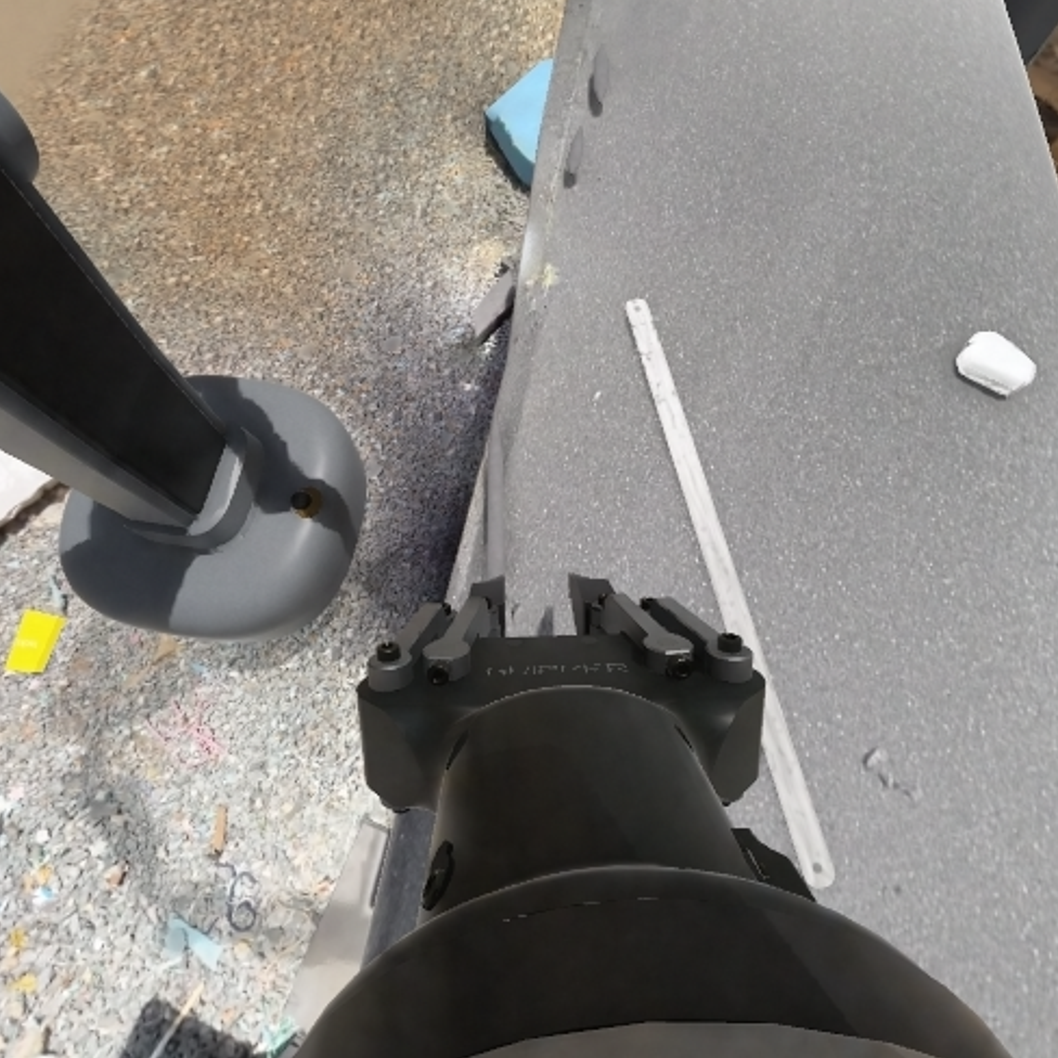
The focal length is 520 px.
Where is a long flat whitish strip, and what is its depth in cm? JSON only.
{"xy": [807, 837], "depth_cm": 22.3}
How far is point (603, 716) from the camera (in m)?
0.083
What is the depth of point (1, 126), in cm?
45.7
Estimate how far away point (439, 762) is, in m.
0.101
